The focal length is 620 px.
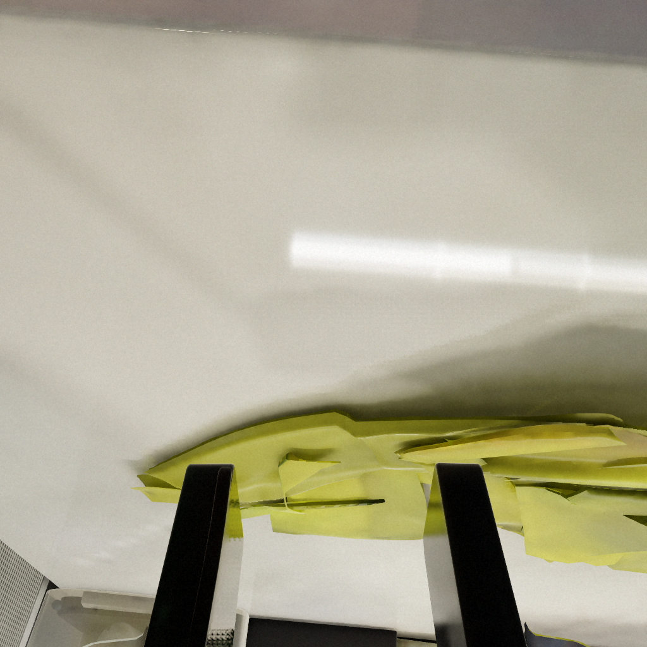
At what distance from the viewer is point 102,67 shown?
10.4 centimetres

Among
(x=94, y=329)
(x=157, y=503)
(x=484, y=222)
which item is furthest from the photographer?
(x=157, y=503)

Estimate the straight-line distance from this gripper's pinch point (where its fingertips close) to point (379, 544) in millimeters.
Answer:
215

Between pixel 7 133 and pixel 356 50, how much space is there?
0.068 meters

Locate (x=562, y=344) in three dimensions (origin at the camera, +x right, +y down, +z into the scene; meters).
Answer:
(0.061, 0.005, 0.158)

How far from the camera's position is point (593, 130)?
0.350ft

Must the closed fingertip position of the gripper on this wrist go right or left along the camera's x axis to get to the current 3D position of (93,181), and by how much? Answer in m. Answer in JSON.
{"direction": "left", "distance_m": 0.048}

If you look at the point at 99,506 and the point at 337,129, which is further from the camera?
the point at 99,506

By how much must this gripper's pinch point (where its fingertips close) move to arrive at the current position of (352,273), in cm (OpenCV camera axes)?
(0.5, -4.1, 3.9)

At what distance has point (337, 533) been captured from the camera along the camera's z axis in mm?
268

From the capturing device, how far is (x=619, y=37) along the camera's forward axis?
100mm

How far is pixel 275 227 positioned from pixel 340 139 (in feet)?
0.088

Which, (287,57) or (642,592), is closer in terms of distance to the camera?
(287,57)

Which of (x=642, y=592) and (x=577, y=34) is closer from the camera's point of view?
(x=577, y=34)

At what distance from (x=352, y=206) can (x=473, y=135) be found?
0.091 feet

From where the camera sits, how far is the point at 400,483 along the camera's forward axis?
0.719ft

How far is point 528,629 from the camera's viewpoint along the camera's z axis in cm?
7.7

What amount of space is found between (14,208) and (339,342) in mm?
83

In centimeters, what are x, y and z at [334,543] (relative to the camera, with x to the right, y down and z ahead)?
(0.5, 10.9, 30.4)

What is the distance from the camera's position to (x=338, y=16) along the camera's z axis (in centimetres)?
10.0

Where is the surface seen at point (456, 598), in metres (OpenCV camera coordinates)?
(0.017, 0.035, 0.079)

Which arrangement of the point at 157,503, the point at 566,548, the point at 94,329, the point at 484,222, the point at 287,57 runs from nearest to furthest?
the point at 287,57 → the point at 484,222 → the point at 94,329 → the point at 566,548 → the point at 157,503

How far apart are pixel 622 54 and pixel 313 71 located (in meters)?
0.049

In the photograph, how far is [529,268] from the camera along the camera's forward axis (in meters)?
0.136

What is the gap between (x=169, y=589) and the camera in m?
0.078

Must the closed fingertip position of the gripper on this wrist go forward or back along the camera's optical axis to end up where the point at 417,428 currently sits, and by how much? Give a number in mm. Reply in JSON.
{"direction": "forward", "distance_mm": 71}

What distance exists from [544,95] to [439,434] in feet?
0.317
